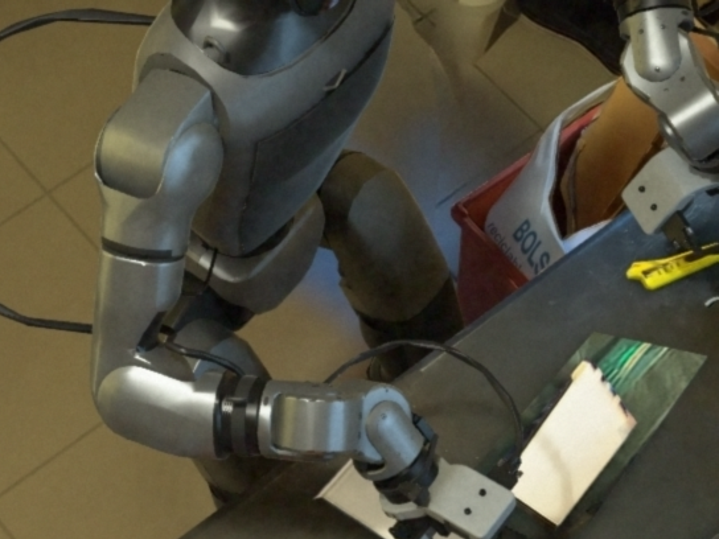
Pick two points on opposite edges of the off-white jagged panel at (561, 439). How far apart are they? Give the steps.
True size ≈ 7.2 cm
Edge pixels: (535, 419), (601, 470)
Size in pixels = sqrt((601 - 535)^2 + (470 - 419)^2) = 83 px
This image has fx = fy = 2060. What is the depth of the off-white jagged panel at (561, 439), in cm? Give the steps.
Distance from the camera = focal length * true size / size in pixels = 2060 * 7.2 / 83 = 178.7 cm
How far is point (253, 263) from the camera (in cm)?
186.8
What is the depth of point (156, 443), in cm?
158.2
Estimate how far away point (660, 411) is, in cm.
179.5
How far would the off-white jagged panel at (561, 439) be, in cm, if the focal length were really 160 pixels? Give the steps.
Distance from the camera = focal length * true size / size in pixels = 160 * 7.2 / 83 = 13.9 cm
